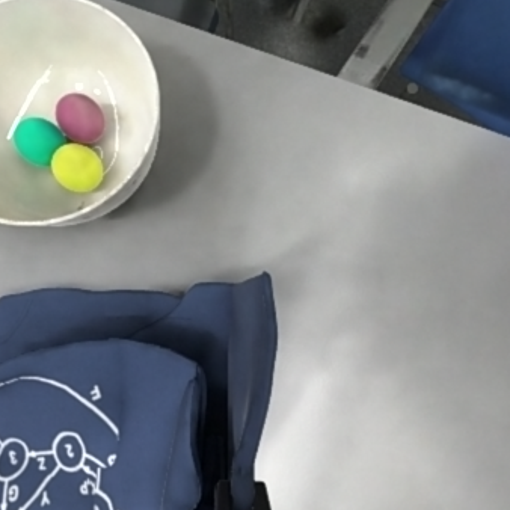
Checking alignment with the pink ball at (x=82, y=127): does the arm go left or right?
left

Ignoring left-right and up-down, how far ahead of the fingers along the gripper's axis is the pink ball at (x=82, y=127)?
Around 10.2 centimeters to go.

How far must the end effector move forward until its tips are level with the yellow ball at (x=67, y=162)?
Approx. 9.5 centimeters.

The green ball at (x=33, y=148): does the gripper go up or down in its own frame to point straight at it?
The gripper should go up.

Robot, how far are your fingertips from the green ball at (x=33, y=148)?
28.0 centimeters in a straight line.

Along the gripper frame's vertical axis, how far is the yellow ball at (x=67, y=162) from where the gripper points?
The gripper should go 19.2 centimeters up.

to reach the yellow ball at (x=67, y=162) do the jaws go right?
No

